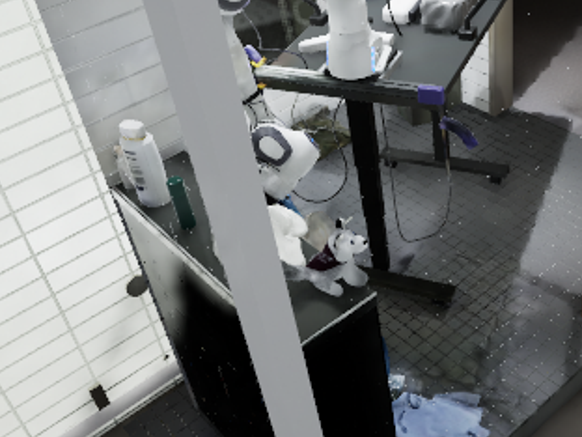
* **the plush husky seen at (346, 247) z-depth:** 1.60 m
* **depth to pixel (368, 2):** 2.76 m
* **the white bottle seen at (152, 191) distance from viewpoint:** 1.96 m
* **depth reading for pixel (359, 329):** 1.65 m
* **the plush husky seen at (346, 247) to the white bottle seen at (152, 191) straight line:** 0.58 m
